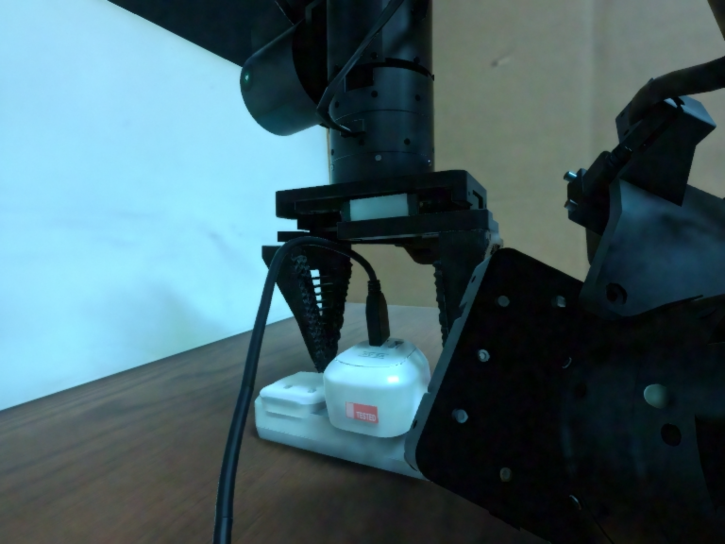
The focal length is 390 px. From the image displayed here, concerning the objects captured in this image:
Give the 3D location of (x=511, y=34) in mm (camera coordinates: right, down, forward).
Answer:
(210, -335, 546)

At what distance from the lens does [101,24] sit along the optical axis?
36.4 cm

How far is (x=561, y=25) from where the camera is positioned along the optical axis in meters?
0.517

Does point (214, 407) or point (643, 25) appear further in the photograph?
point (643, 25)

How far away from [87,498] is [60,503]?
1.1cm

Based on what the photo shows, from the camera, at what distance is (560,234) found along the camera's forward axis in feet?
1.793

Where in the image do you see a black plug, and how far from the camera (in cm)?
(375,305), 21.6 cm

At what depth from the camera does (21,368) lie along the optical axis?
0.307 m

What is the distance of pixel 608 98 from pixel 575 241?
0.187 meters

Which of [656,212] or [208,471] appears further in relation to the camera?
[208,471]

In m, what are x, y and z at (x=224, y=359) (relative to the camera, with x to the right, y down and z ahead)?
(-0.145, 0.091, 0.405)

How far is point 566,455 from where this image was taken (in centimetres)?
8.2

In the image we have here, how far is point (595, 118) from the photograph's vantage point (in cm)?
51.3

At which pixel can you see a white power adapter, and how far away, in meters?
[389,406], 0.182 meters

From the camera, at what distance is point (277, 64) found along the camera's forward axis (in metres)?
0.228

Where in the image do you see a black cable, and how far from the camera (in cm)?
[229,454], 10.2 cm

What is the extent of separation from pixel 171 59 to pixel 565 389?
0.501 metres

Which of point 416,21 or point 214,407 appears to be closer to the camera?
point 416,21

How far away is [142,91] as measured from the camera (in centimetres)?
39.8

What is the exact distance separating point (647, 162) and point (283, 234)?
0.167m
